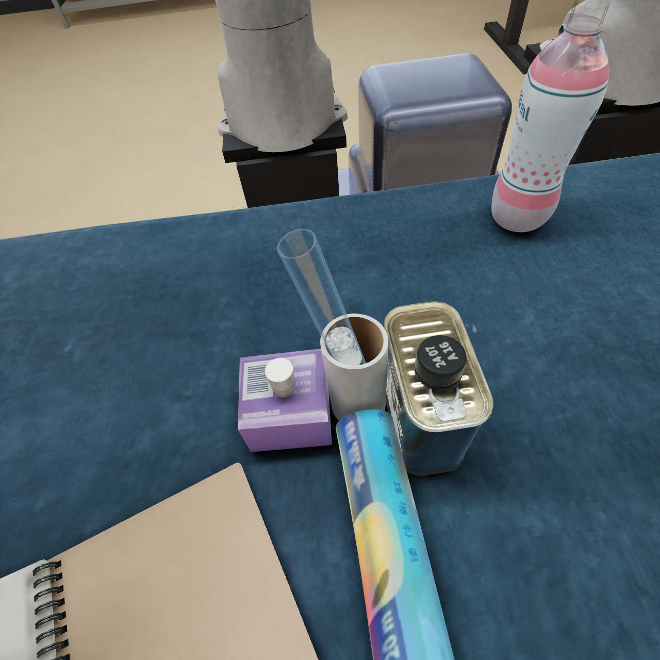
(1) Using depth, how far is the spot at x=263, y=395 from the long blue roll near x=398, y=625? Use mm.
Solution: The distance separating the spot at x=263, y=395 and the long blue roll near x=398, y=625 is roughly 170 mm.
(2) Estimate, in the real 3D scene, the distance from the spot at x=273, y=145 to the clear cylinder near x=325, y=315. Use mm.
Solution: distance from the spot at x=273, y=145 to the clear cylinder near x=325, y=315 is roughly 417 mm
(3) 100 mm: is the long blue roll near x=398, y=625 farther than that from the camera?
Solution: Yes.
